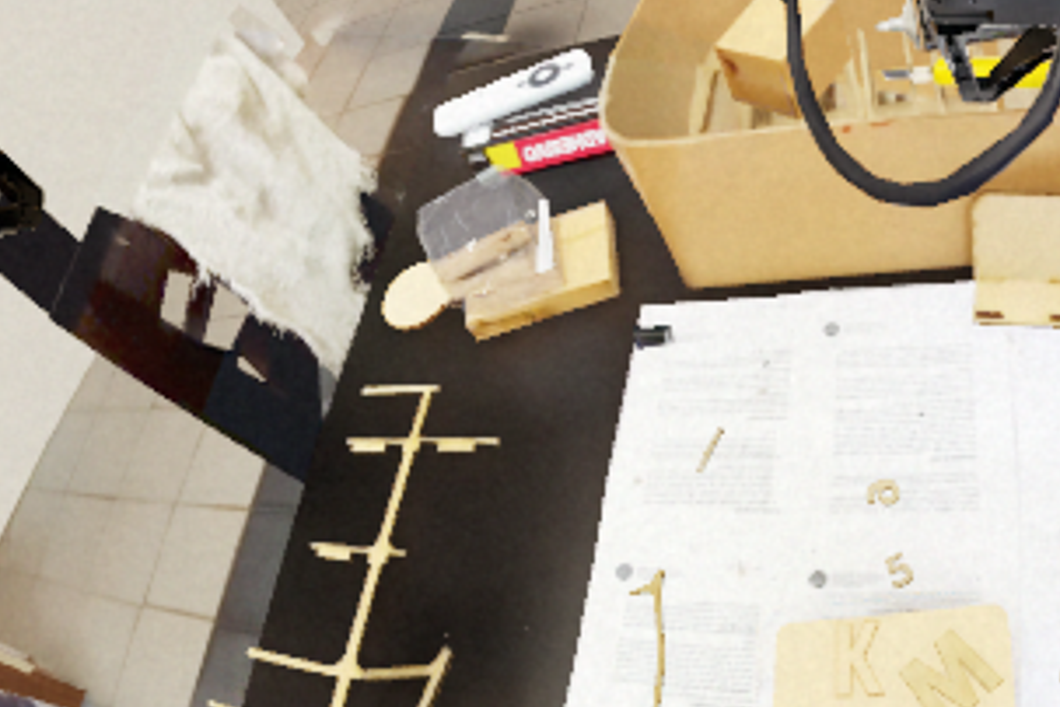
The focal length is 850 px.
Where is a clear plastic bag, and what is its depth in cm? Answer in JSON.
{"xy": [477, 222], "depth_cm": 49.9}
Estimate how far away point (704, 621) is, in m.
0.380
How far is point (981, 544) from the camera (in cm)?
34.8
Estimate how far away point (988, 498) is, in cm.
35.8
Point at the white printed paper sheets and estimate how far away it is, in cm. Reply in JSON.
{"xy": [841, 372], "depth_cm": 42.7}
